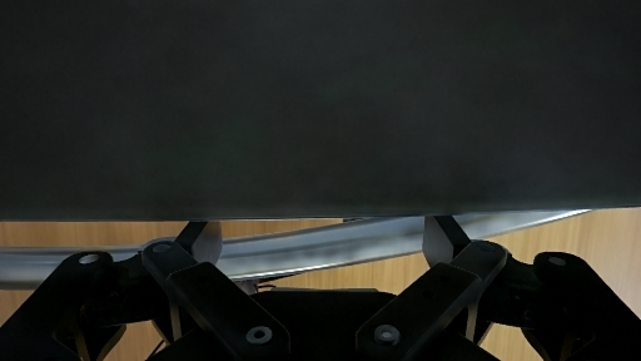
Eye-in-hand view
The estimated depth of point 228,261 from the camera is 20.7 centimetres.
Only counting the approach direction, point 30,272 is forward of the fingertip plane by 1.5 centimetres.
To bring the jaws onto point 228,261 vertically in the wrist view, the gripper should travel 3.3 centimetres down.
The displacement from the fingertips to point 533,223 in the end-effector frame is 10.4 centimetres right, 1.1 centimetres down and 1.3 centimetres forward.
The sideways and vertical offset from the gripper's axis to point 30,272 is 15.3 centimetres left and 4.0 centimetres down.
